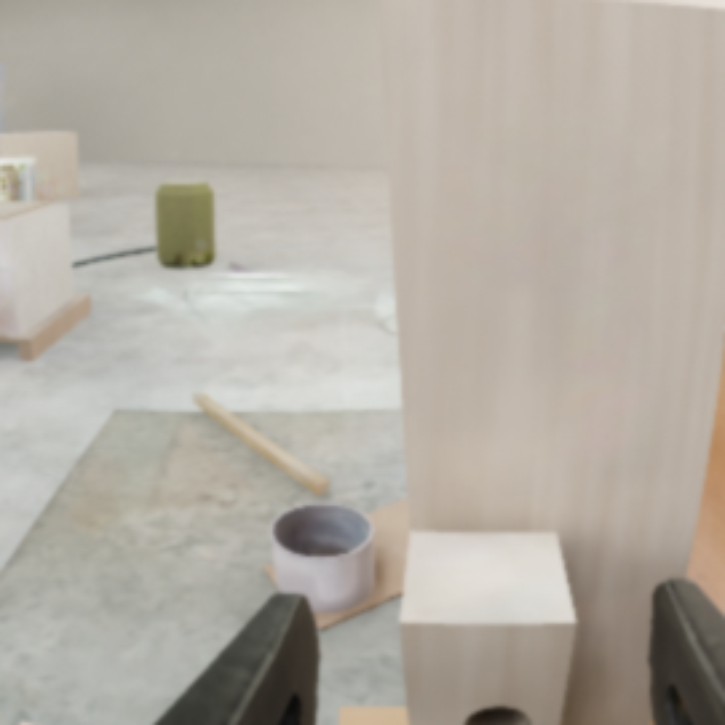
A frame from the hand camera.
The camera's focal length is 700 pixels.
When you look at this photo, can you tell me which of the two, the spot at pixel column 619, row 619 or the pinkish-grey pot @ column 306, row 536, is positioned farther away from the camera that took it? pinkish-grey pot @ column 306, row 536
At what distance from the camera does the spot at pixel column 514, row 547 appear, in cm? 9.6
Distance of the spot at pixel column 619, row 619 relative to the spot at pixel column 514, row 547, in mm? 26
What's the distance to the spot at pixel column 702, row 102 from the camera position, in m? 0.075
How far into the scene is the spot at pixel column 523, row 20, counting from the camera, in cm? 7.5
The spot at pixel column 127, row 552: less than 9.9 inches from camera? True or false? false
